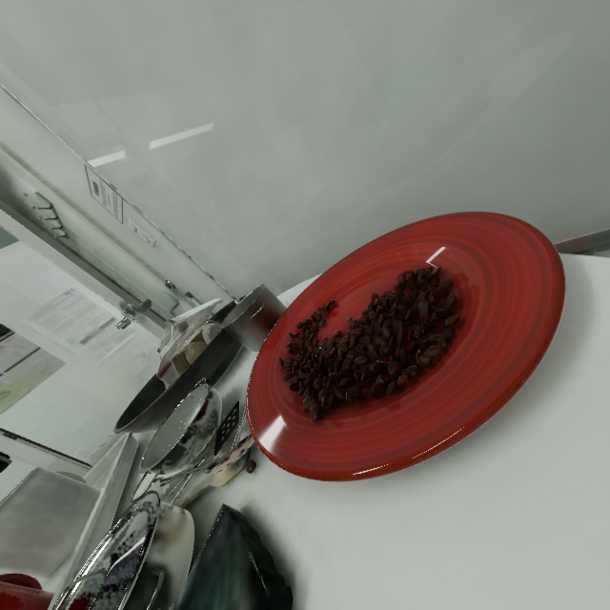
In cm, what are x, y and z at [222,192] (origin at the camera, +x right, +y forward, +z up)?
(-20.0, 50.2, 27.4)

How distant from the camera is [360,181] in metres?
0.352

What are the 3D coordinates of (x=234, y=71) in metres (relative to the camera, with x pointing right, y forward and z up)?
(-0.109, 0.320, 0.363)

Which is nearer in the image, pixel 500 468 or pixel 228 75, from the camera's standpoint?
pixel 500 468

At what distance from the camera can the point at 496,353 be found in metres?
0.090

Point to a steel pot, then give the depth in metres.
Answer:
[255, 326], 0.286 metres

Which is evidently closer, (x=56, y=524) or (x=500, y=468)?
(x=500, y=468)

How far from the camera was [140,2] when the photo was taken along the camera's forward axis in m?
0.312

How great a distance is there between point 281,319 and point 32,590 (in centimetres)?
31.6

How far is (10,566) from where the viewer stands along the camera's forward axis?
0.228m

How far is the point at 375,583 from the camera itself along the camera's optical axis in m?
0.080

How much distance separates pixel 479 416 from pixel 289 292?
0.399m

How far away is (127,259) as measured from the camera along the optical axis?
1167 millimetres

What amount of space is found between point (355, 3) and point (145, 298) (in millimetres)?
1927

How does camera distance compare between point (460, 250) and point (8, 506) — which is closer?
point (460, 250)

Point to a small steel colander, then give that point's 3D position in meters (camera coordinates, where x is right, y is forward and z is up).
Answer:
(196, 424), at (-0.105, 0.201, -0.117)

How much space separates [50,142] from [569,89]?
1253mm

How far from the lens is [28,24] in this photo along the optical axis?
0.417m

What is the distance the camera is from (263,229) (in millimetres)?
528
